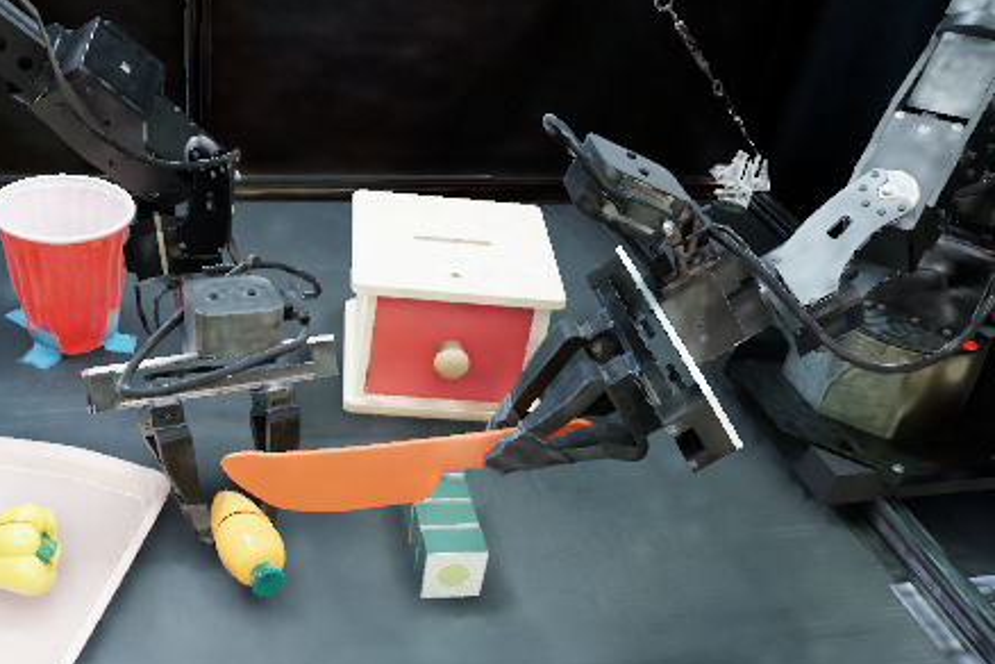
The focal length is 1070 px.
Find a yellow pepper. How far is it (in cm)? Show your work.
Position in the image: (10, 565)
Endpoints: (0, 525), (0, 588)
Size in the image = 588 − 525 = 63 px
True size ≈ 3.5 cm
Depth = focal length × true size ÷ size in the image = 1070 × 3.5 ÷ 63 = 59.4 cm
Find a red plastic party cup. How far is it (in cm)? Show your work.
Position in the image: (48, 230)
Endpoints: (55, 175), (86, 352)
Size in the image = √((86 − 55)² + (352 − 175)²) = 180 px
True size ≈ 13.5 cm
Depth = focal length × true size ÷ size in the image = 1070 × 13.5 ÷ 180 = 80.2 cm
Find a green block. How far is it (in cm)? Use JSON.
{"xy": [450, 517], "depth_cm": 65.5}
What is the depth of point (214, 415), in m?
0.773
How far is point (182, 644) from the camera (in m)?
0.601
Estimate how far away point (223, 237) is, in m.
0.636
